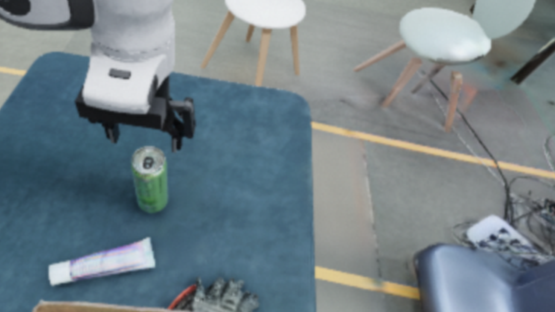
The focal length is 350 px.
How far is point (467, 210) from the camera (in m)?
1.71
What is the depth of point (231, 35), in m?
2.30
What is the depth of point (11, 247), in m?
0.60
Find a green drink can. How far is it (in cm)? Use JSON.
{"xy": [148, 183], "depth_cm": 58.0}
